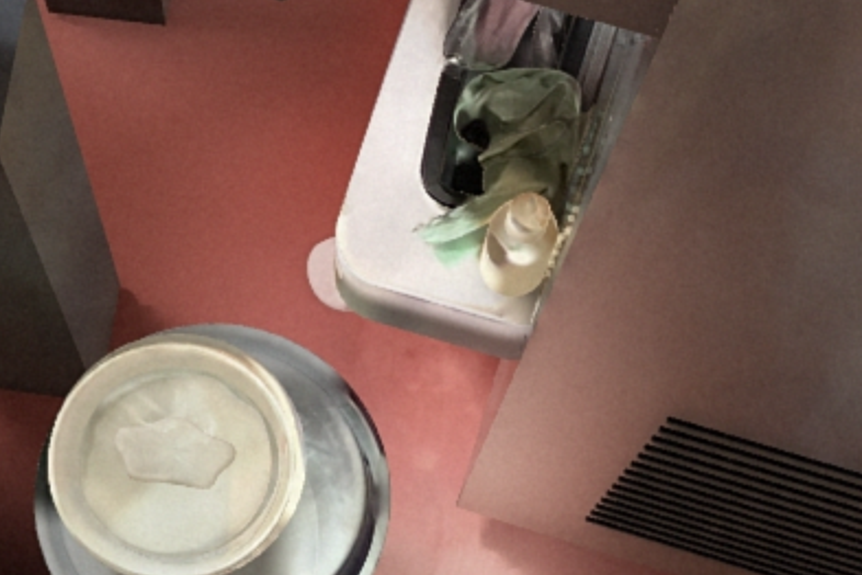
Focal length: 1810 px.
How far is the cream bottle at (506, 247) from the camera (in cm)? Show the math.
True span ≈ 4.4 cm
Edges: (484, 240), (547, 261)
Apparent span = √((547 - 484)² + (261 - 240)²) = 66 px
Depth = focal length × true span / apparent span = 1810 × 4.4 / 66 = 120.7 cm
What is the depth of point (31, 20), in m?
1.388
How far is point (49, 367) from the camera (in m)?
1.890
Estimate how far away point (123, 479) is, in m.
1.462
